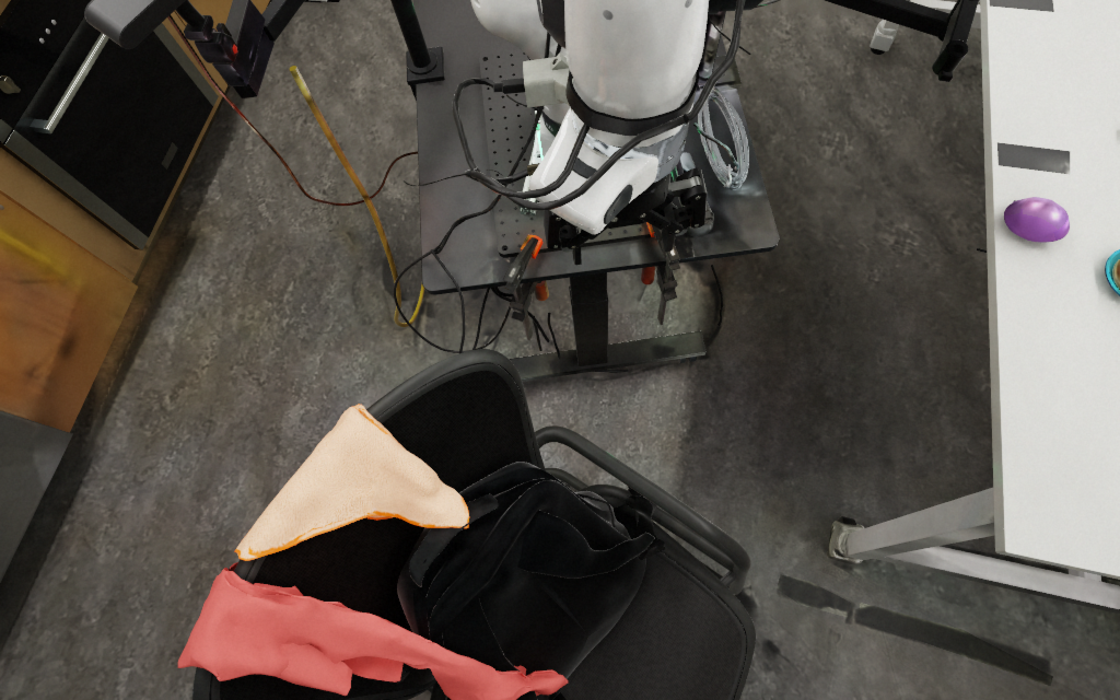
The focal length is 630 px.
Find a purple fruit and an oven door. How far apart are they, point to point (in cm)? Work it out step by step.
Purple fruit: pixel (1043, 229), depth ≈ 92.0 cm
Oven door: pixel (86, 109), depth ≈ 162.1 cm
Offset across the image ≈ 196.6 cm
Depth offset = 162.1 − 92.0 = 70.1 cm
Straight-line distance = √(offset across the image² + depth offset²) = √(196.6² + 70.1²) = 208.7 cm
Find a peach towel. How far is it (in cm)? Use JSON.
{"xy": [386, 481], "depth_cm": 75.5}
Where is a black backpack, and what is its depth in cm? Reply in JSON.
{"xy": [556, 599], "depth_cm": 93.7}
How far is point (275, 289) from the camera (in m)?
1.96
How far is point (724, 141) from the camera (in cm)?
113.2
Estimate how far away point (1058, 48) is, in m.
1.10
